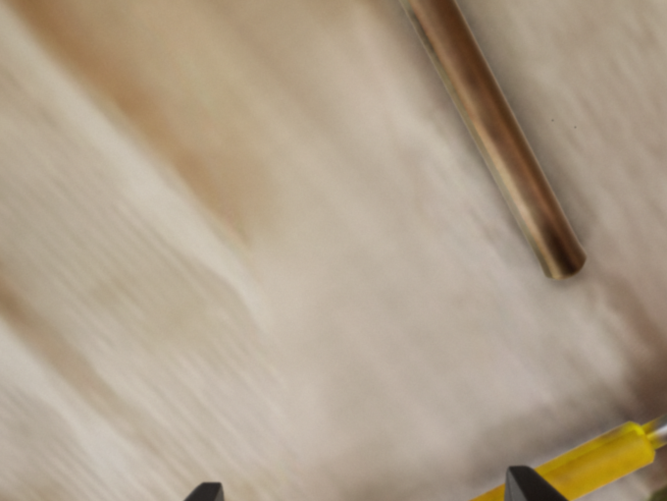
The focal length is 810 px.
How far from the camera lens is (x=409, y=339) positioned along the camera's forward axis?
17.6cm

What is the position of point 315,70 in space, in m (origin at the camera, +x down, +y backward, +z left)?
(-0.035, -0.157, 0.004)

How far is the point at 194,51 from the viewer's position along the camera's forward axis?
0.156 meters

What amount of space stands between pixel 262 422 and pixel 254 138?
6.6cm

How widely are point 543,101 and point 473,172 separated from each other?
19 millimetres

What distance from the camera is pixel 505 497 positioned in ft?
0.354

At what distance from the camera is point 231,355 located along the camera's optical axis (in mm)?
179

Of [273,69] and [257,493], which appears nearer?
[273,69]

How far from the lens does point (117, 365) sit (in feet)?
0.594

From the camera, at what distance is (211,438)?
0.612 ft

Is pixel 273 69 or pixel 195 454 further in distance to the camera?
pixel 195 454

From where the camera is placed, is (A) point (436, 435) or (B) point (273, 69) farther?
(A) point (436, 435)

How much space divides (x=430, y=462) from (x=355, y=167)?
0.235ft

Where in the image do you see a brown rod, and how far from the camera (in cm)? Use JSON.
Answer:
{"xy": [497, 143], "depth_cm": 15.2}

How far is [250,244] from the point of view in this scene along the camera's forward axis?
17.0 cm

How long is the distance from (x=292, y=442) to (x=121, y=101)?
0.084 meters

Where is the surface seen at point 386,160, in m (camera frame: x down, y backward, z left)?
(-0.018, -0.162, -0.011)

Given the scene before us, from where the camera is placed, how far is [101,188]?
0.547 feet
